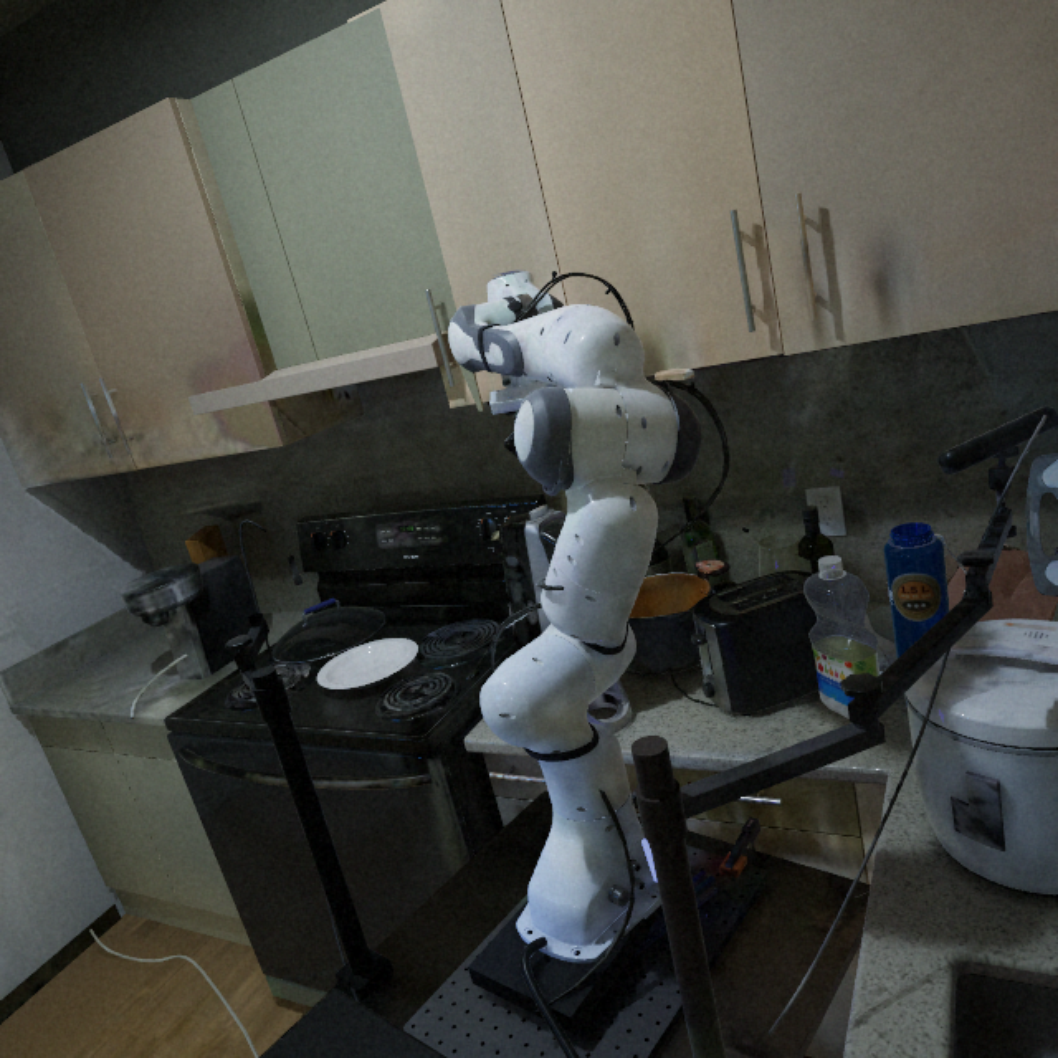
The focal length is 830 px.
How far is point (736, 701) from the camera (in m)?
1.472
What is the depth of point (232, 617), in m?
2.372
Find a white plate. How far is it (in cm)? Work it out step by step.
Location: (356, 673)
Edge pixels: (317, 682), (417, 648)
Size in the image = sqrt((417 - 317)^2 + (682 - 648)^2) = 106 px
True size: about 23.4 cm
Depth = focal length * true size / size in the image = 830 * 23.4 / 106 = 183.2 cm
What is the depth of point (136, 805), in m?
2.398
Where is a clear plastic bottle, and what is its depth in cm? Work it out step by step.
Location: (832, 609)
Edge pixels: (812, 642), (869, 631)
Size in the image = sqrt((869 - 812)^2 + (642 - 631)^2) = 58 px
True size: about 9.8 cm
Depth = focal length * true size / size in the image = 830 * 9.8 / 58 = 140.2 cm
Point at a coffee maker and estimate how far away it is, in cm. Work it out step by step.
Location: (209, 599)
Edge pixels: (174, 565), (197, 679)
Size in the image = sqrt((197 - 174)^2 + (679 - 565)^2) = 116 px
True size: about 32.0 cm
Depth = focal length * true size / size in the image = 830 * 32.0 / 116 = 229.0 cm
